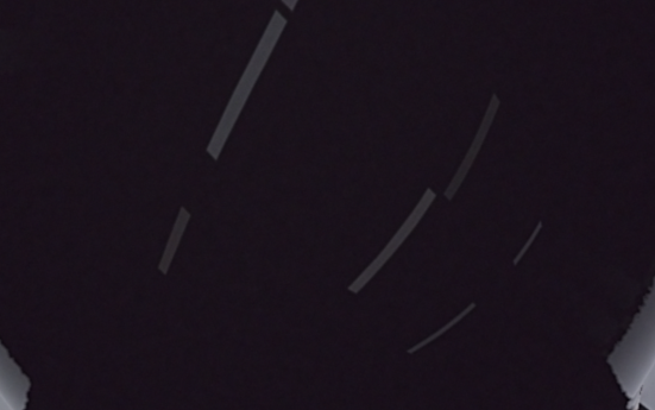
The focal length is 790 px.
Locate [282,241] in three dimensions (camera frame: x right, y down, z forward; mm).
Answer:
(-2, 2, 39)

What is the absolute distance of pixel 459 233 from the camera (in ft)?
0.130

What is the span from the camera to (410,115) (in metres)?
0.038

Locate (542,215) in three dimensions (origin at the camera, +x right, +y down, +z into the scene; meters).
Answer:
(0.011, 0.001, 0.041)

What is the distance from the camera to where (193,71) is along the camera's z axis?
1.49 inches

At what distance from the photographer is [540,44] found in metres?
0.039

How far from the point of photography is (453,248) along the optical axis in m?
0.040

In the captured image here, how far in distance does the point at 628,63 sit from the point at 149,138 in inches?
1.01

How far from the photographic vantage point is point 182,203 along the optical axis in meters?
0.039

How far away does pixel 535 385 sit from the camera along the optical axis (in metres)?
0.045

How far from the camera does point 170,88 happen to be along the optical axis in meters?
0.038

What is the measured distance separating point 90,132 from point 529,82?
2.2 centimetres

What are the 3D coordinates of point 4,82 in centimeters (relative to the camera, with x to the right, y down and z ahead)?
(-1.7, -0.6, 4.2)

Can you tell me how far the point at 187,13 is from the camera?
38 millimetres
